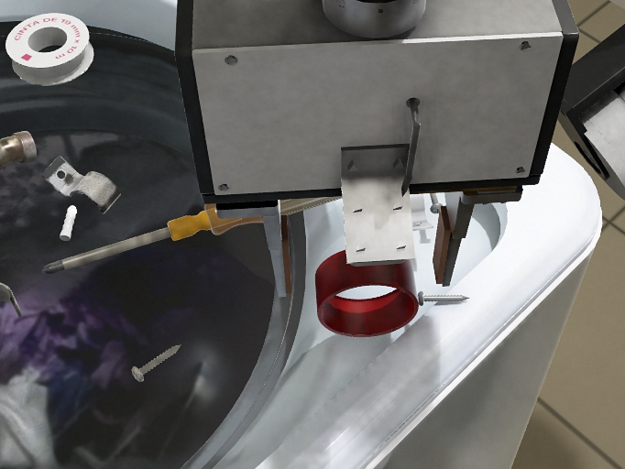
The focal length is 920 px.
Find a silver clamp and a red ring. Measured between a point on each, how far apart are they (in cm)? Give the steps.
Silver clamp: at (100, 186), depth ≈ 53.8 cm
Red ring: at (389, 321), depth ≈ 49.3 cm
Gap in the image plane ≈ 18.2 cm
Depth gap = 53.8 - 49.3 = 4.5 cm
Straight-line distance = √(gap in the image plane² + depth gap²) = √(18.2² + 4.5²) = 18.7 cm
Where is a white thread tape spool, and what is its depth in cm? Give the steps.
Position in the image: (65, 65)
Opposite edges: (12, 59), (88, 39)
Size in pixels = √((88 - 12)² + (59 - 39)²) = 79 px
Actual size ≈ 5.0 cm
Depth = focal length · actual size / size in pixels = 920 · 5.0 / 79 = 58.2 cm
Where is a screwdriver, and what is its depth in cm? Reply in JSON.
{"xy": [216, 224], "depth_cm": 51.9}
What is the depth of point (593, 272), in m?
1.61
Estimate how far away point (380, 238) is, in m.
0.37
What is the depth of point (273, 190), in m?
0.38
